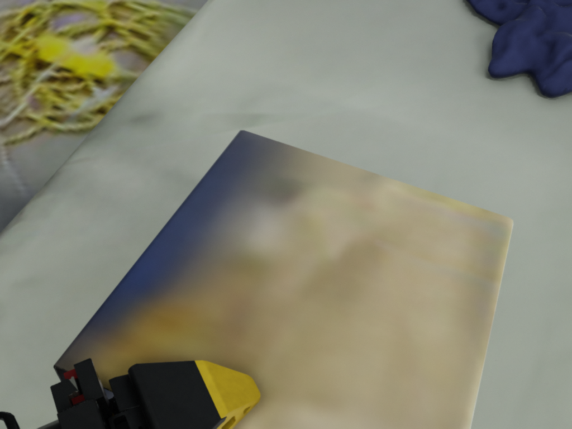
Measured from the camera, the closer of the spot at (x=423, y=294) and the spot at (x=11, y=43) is the spot at (x=423, y=294).
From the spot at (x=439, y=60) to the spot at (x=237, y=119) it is 266 mm.
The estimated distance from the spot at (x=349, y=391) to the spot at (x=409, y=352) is 46 mm.
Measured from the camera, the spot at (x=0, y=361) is 540 mm away.
